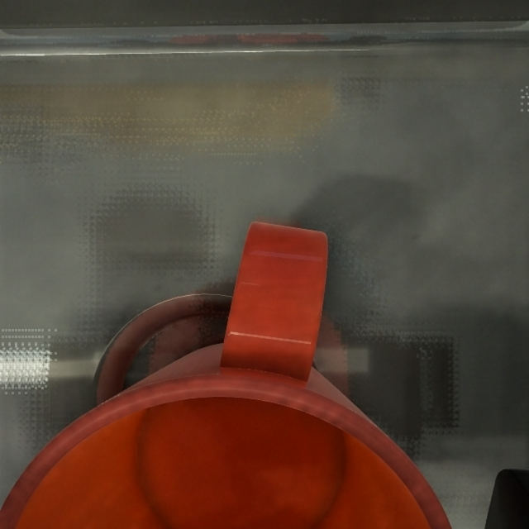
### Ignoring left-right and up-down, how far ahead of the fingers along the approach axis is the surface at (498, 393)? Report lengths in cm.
Approximately 1.5 cm.

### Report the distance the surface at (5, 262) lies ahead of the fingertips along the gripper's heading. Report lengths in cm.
Approximately 2.2 cm.

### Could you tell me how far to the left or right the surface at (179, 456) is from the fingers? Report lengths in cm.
Left 1.2 cm.

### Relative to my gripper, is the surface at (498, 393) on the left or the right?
Right.

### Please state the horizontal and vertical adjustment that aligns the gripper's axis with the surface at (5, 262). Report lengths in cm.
Left 4.6 cm / up 3.2 cm.

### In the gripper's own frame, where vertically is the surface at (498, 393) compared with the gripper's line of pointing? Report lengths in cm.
Up 0.6 cm.

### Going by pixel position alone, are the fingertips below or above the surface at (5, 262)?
Below.

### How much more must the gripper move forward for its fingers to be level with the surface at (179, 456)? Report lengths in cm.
Approximately 0.9 cm.

